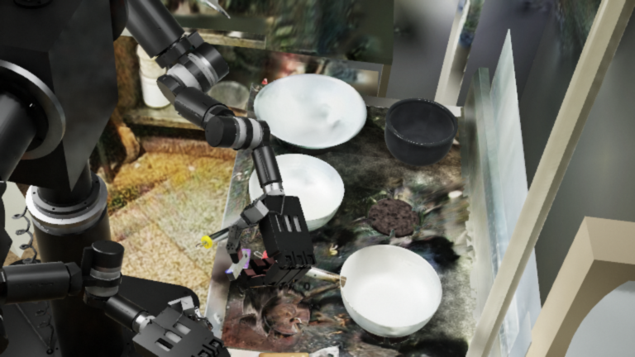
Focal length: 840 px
<question>Which of the two, the pan near (373,292) or the white pan near (284,101), is further from the camera?</question>
<answer>the white pan</answer>
<question>Give your best guess for how wide the black pot near (412,124) is. I need it in meters.</question>
<answer>0.20 m</answer>
<question>Let me check the distance from the white pan near (284,101) to the pan near (373,292). I need it in meters.</question>
<answer>0.70 m</answer>
<question>Find the distance between the black pot near (412,124) and the camera. I need it in meters.</question>
<answer>2.51 m</answer>
